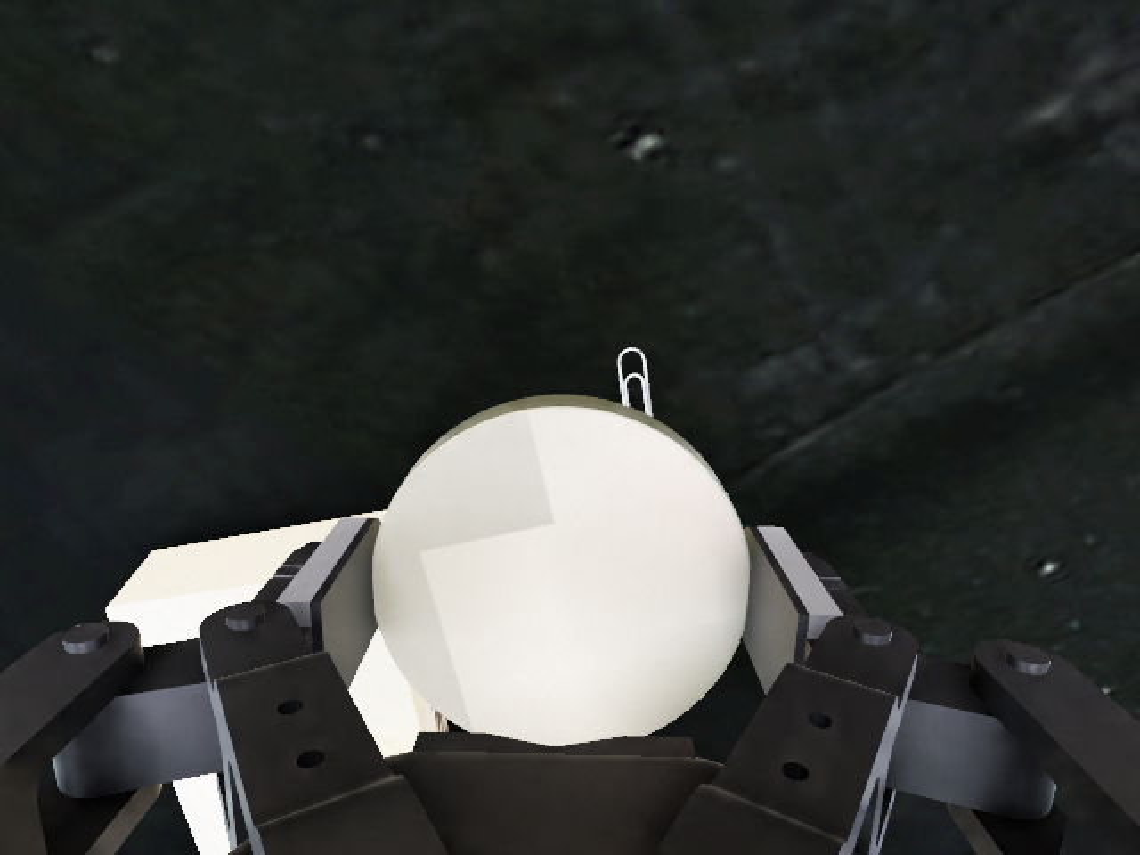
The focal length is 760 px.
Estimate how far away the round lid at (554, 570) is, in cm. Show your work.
Actual size ~ 7.1 cm
Endpoints: (372, 570), (749, 570)
Apparent size = 749 - 372 = 377 px
Depth = focal length * actual size / apparent size = 760 * 7.1 / 377 = 14.3 cm
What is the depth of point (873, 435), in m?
0.21
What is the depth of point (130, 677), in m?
0.10
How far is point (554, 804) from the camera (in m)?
0.07
